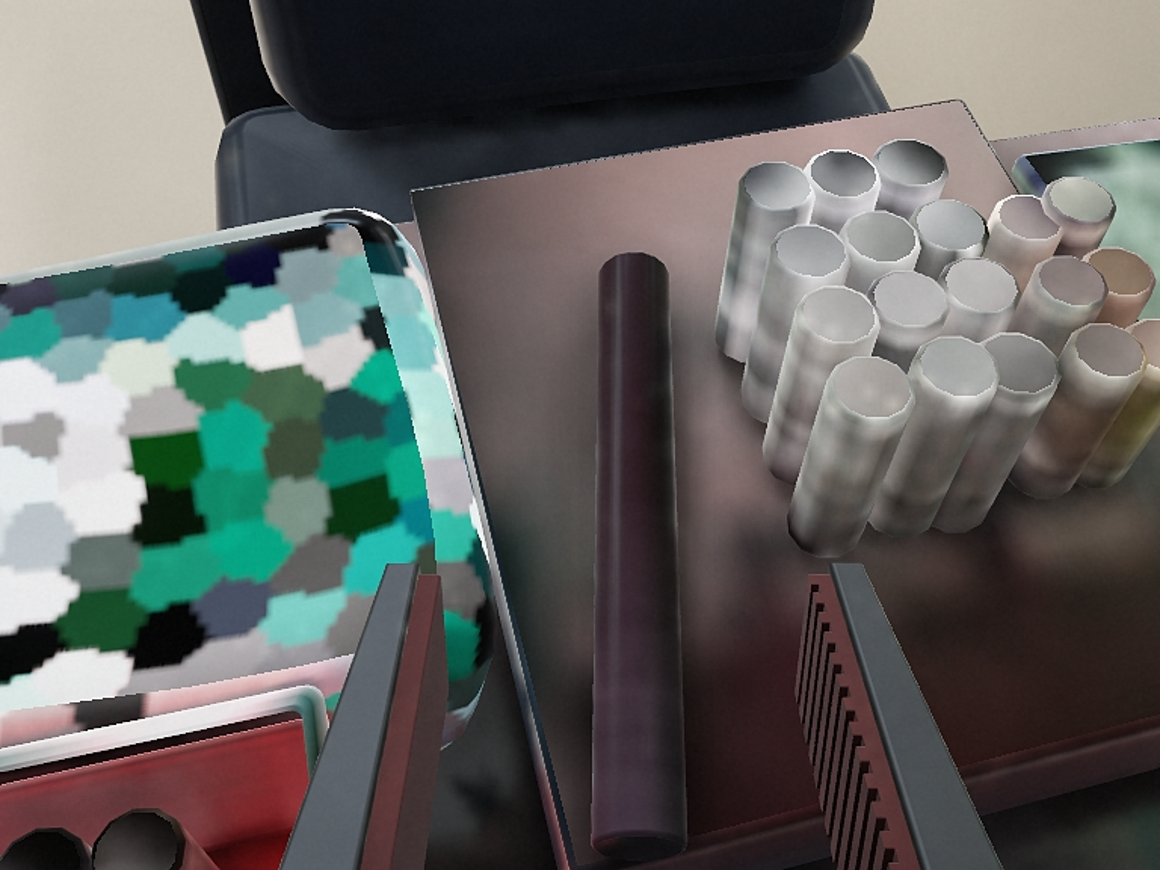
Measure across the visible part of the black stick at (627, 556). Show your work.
Real size: about 1.6 cm
Edge pixels: (595, 556), (678, 556)
Size in pixels = 678 - 595 = 83 px
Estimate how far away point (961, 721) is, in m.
0.228
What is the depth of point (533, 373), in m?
0.275
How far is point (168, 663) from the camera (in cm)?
21.8
